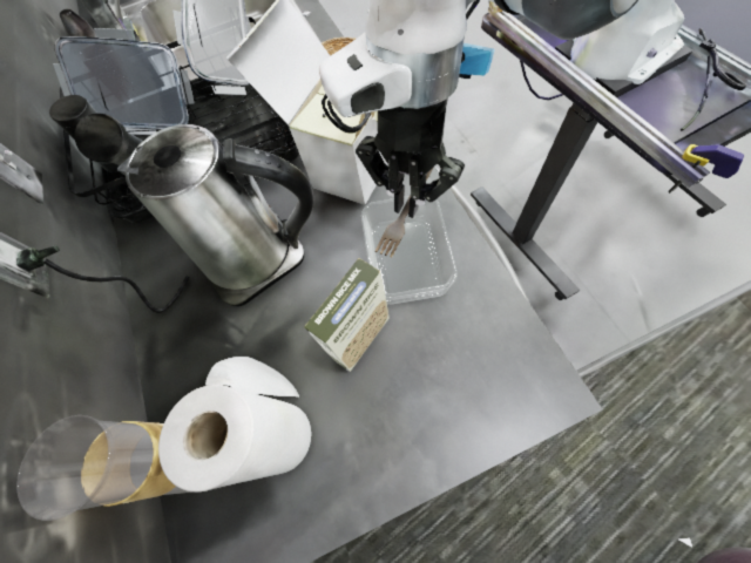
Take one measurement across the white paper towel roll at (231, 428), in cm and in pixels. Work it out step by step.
Actual size ≈ 12.8 cm
Edges: (216, 363), (243, 481)
Apparent size = √((243 - 216)² + (481 - 363)²) = 121 px
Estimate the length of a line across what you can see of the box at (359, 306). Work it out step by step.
Actual size ≈ 11.1 cm
Edges: (326, 350), (382, 278)
Apparent size = √((382 - 326)² + (350 - 278)²) = 91 px
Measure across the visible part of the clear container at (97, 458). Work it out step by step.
Actual size ≈ 8.7 cm
Edges: (89, 416), (107, 505)
Apparent size = √((107 - 89)² + (505 - 416)²) = 91 px
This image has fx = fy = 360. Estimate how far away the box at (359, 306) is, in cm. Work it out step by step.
Distance from the camera = focal length · actual size / apparent size = 360 · 11.1 / 91 = 43.9 cm
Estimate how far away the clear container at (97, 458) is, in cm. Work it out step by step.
Distance from the camera = focal length · actual size / apparent size = 360 · 8.7 / 91 = 34.4 cm
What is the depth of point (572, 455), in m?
1.23
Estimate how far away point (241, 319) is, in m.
0.60
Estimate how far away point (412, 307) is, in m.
0.58
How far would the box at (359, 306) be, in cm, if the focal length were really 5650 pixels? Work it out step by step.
Distance from the camera = focal length · actual size / apparent size = 5650 · 11.1 / 91 = 689.2 cm
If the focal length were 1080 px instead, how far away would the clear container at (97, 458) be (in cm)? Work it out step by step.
Distance from the camera = focal length · actual size / apparent size = 1080 · 8.7 / 91 = 103.3 cm
